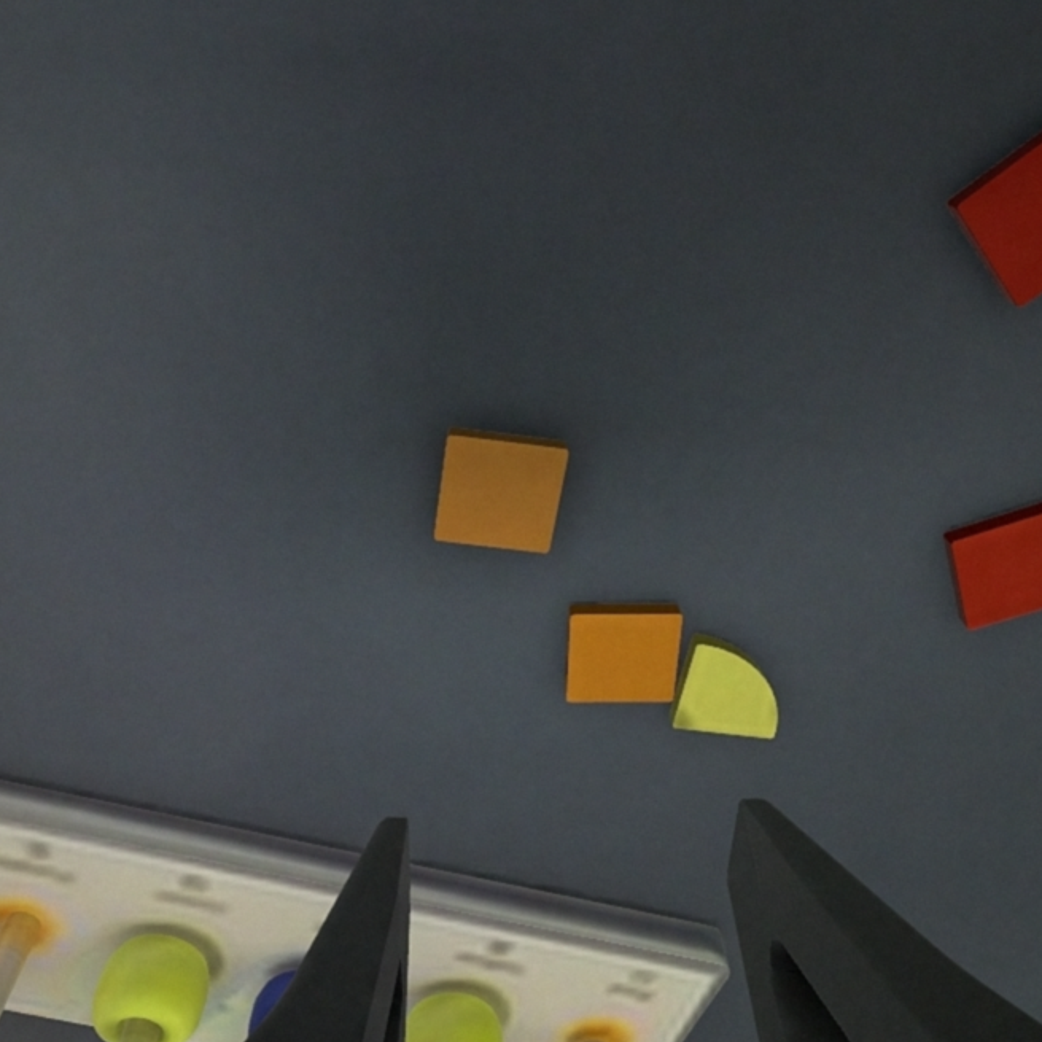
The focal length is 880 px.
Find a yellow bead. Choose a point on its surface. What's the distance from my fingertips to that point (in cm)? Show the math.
Where the fingertips would meet: pixel (569, 843), depth ≈ 11.0 cm
Yellow bead: pixel (134, 975), depth ≈ 21.5 cm
Ahead = object depth − fingertip depth = 21.5 − 11.0 = 10.5 cm
Right of the fingertips ≈ -9.3 cm
Down from the fingertips ≈ 7.8 cm
Total distance = √(ahead² + right² + down²) = √(10.5² + (-9.3)² + 7.8²) = 16.0 cm
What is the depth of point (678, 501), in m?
0.187
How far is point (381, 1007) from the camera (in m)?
0.079
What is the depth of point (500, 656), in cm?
20.5
